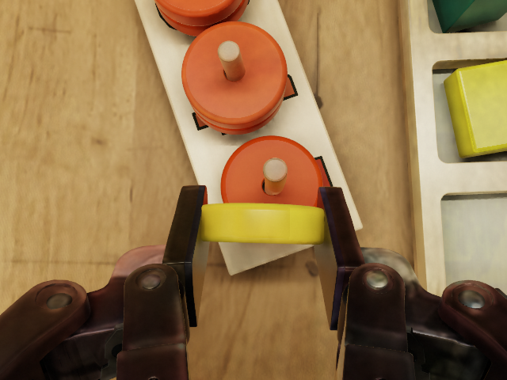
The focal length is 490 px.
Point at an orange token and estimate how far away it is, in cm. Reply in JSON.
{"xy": [222, 104], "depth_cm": 16.9}
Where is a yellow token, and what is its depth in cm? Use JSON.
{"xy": [217, 229], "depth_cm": 12.6}
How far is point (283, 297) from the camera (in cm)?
19.6
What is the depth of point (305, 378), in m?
0.19
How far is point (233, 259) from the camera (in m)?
0.18
